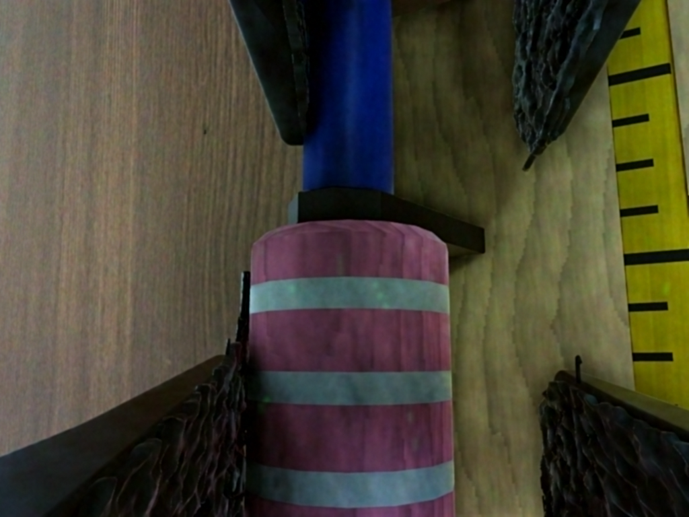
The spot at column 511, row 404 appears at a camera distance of 4.0 in.
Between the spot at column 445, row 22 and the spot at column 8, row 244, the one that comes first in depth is the spot at column 445, row 22.
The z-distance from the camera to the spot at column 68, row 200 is 13.7 in.
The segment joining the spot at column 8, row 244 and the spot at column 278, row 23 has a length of 14.2 in.
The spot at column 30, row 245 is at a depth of 14.1 in.
